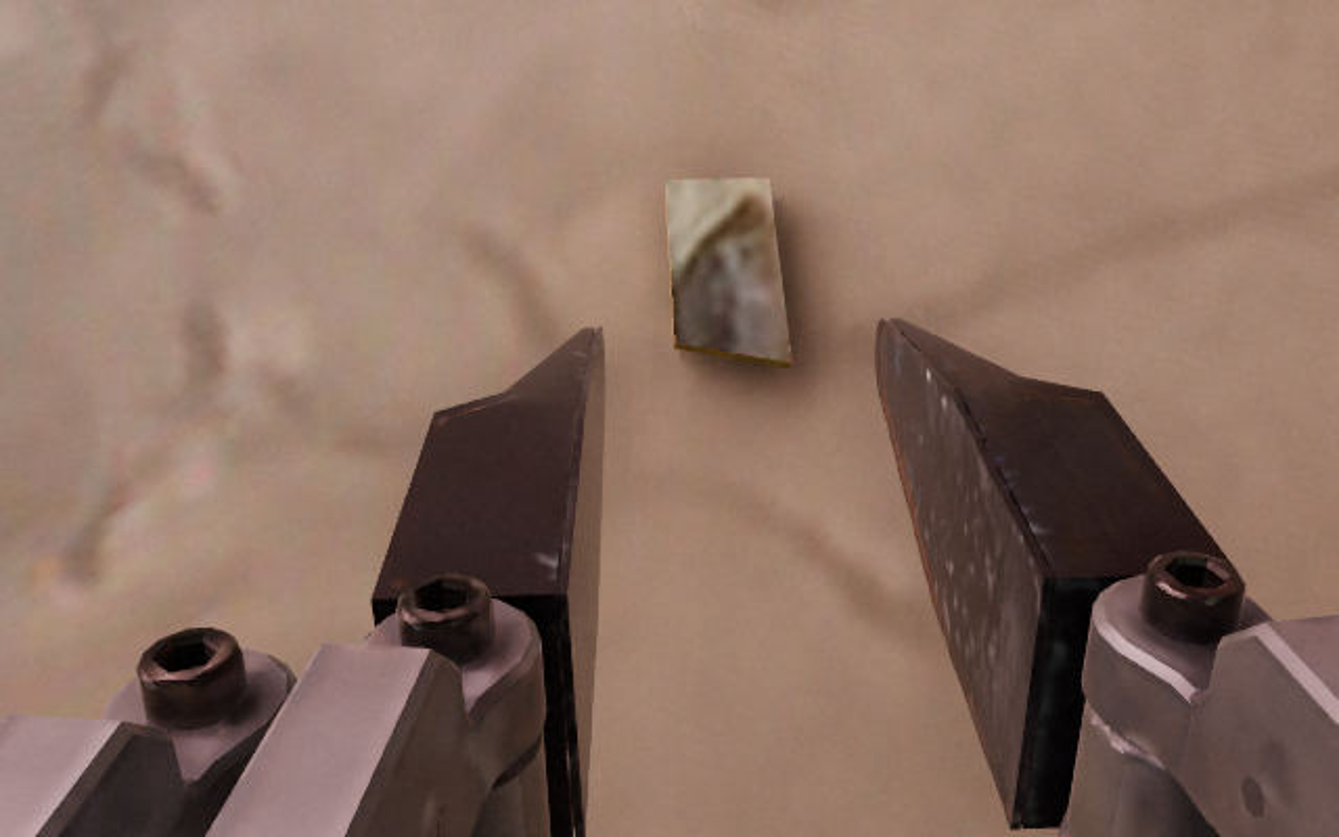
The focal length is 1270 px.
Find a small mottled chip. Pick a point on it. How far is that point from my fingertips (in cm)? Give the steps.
Where the fingertips would meet: pixel (740, 347), depth: about 13.5 cm
Small mottled chip: pixel (739, 250), depth: about 15.8 cm
Ahead = object depth - fingertip depth = 15.8 - 13.5 = 2.3 cm
Right of the fingertips: about 0.1 cm
Down from the fingertips: about -1.3 cm
Total distance = sqrt(ahead^2 + right^2 + down^2) = sqrt(2.3^2 + 0.1^2 + (-1.3)^2) = 2.6 cm
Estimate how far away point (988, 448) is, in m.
0.092
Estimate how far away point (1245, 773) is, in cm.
6.0
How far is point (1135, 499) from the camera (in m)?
0.085
